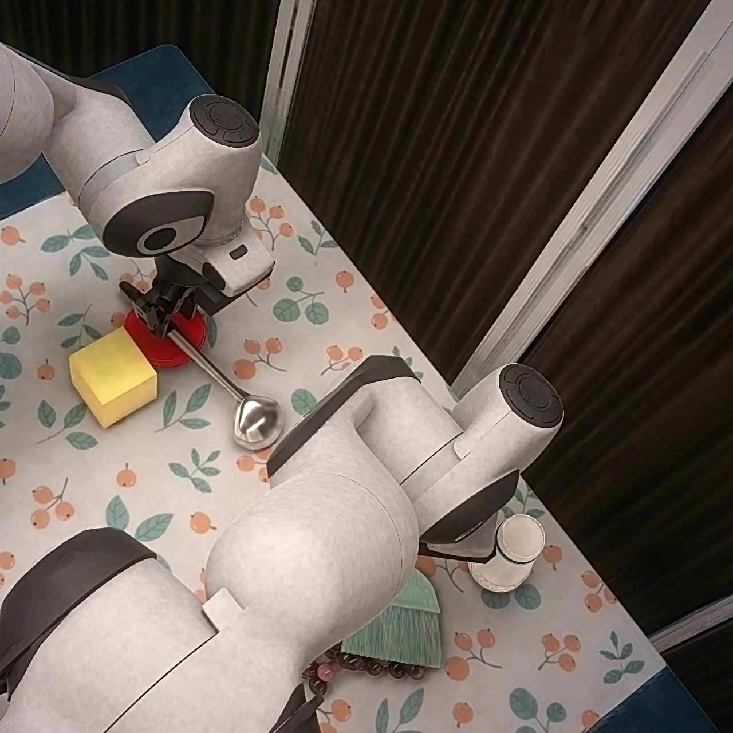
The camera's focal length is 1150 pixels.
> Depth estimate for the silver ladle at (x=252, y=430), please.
1.30 m or so.
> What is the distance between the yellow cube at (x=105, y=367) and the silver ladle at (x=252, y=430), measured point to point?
About 0.18 m apart.
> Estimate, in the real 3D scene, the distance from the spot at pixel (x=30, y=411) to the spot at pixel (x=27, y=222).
I get 0.25 m.
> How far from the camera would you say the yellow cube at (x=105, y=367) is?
Close to 1.27 m.
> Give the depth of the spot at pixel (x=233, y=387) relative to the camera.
I'd say 1.32 m.
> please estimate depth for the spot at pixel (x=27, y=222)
That's 1.41 m.
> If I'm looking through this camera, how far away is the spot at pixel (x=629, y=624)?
I'd say 1.32 m.
